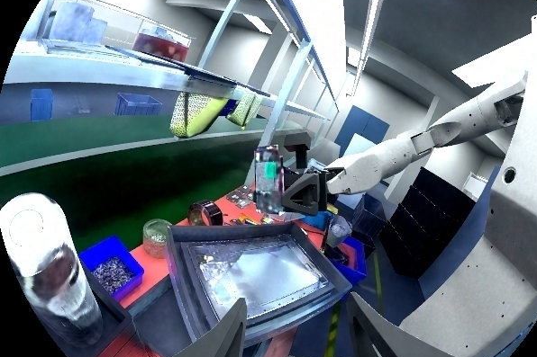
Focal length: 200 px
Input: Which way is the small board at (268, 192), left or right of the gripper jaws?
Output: left
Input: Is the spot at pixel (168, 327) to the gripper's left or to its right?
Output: left
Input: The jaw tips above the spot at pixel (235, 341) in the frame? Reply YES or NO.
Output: YES
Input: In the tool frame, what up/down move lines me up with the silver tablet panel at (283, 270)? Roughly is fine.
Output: 18 cm down
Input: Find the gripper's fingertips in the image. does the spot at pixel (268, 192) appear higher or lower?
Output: higher
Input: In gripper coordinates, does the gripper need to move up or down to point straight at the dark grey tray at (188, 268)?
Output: down
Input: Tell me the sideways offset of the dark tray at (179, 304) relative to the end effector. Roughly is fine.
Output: 17 cm to the left
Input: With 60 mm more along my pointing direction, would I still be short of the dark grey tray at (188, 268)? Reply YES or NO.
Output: YES
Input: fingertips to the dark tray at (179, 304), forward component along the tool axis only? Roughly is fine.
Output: 9 cm
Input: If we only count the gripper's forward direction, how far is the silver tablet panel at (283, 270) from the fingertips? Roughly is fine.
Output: 21 cm
